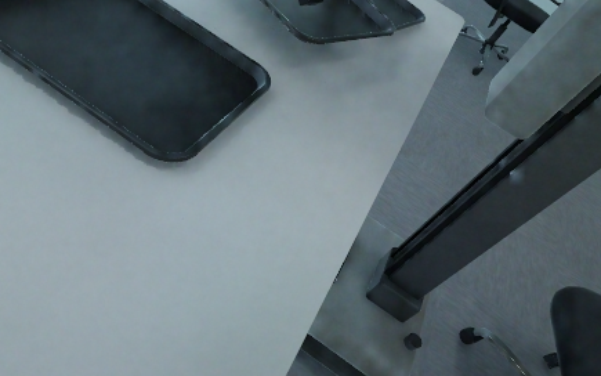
Question: Tell me whether the black tray at (158, 105) is closer to the camera than the spot at pixel (545, 50).
Answer: yes

Question: Checking: how far is the spot at pixel (39, 111) from my camera right now (cm)? Digits only.
Answer: 53.3

Question: Please determine whether the spot at pixel (493, 286) is closer to the camera than the spot at pixel (300, 362).
Answer: no

Question: Looking at this photo, what's the depth of the spot at pixel (148, 367) (cm)? Digits only.
Answer: 41.3

Question: So how far away from us is the spot at pixel (113, 57) in this picture (cm)? Digits only.
Answer: 64.4

Question: How far back from the lens is the spot at pixel (58, 69) (cm)? Digits only.
Answer: 58.3

Question: How distant is the spot at pixel (58, 69) from the spot at pixel (39, 111) (cm)? Digits only.
Answer: 8.5

Question: How far apart are the black tray at (158, 105) and the spot at pixel (545, 50) in real space, point to point (cm)? Digits only.
Answer: 61.7

